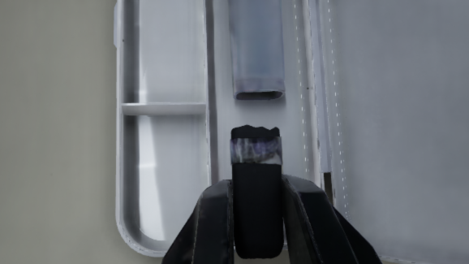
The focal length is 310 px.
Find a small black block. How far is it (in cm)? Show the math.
Pixel: (255, 217)
Edges: (255, 127), (260, 258)
Apparent span = √((260 - 255)² + (258 - 127)²) = 131 px
Real span ≈ 3.9 cm
Depth = focal length · real span / apparent span = 310 · 3.9 / 131 = 9.2 cm
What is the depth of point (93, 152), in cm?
14.7
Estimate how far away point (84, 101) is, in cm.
15.0
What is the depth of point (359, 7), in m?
0.130
